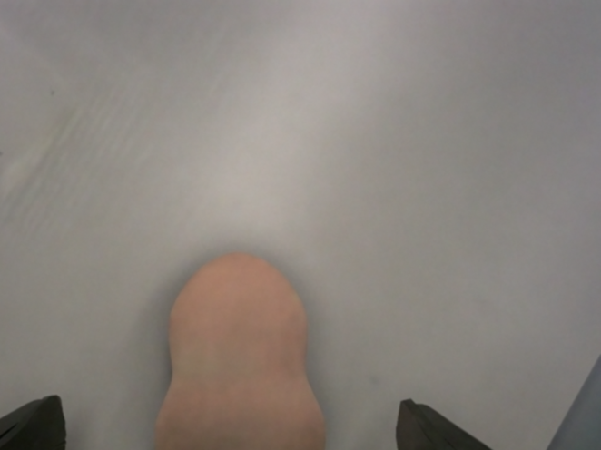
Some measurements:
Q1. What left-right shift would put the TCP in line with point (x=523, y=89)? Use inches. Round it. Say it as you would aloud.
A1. Three inches to the right

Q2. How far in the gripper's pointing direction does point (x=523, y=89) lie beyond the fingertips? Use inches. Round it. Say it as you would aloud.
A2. Three inches

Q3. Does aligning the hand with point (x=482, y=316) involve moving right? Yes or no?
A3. Yes

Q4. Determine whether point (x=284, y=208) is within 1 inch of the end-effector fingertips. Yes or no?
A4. No

